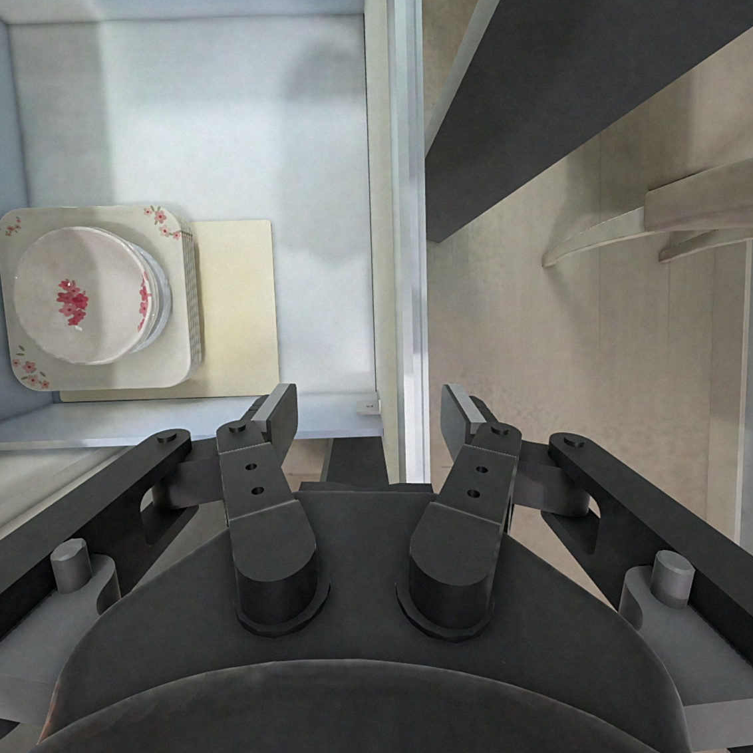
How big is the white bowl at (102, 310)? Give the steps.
Real span ~ 16.0 cm
Opposite edges: (32, 340), (131, 251)
Span in pixels = sqrt((131 - 32)**2 + (340 - 251)**2) = 133 px
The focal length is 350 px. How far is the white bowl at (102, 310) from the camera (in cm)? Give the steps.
Depth = focal length * real span / span in pixels = 350 * 16.0 / 133 = 42.1 cm
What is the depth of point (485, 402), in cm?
104.2
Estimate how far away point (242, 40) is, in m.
0.49
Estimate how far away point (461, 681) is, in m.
0.02
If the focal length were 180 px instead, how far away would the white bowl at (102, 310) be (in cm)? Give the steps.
Depth = focal length * real span / span in pixels = 180 * 16.0 / 133 = 21.7 cm
